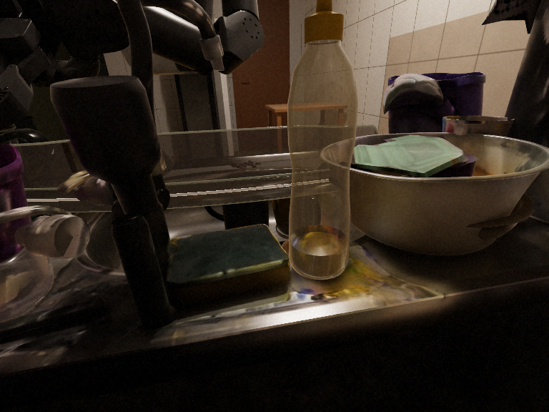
- closer to camera (the printed beaker seen at (487, 128) vs the spot at (497, 348)): The printed beaker seen at (487, 128)
- est. distance the mint green container seen at (414, 151) to the clear plastic bottle seen at (322, 159): 16.3 centimetres
- est. distance the spot at (514, 141) to the printed beaker seen at (487, 128): 5.0 centimetres
- farther from camera (the mint green container seen at (414, 151) vs the spot at (121, 342)): The mint green container seen at (414, 151)
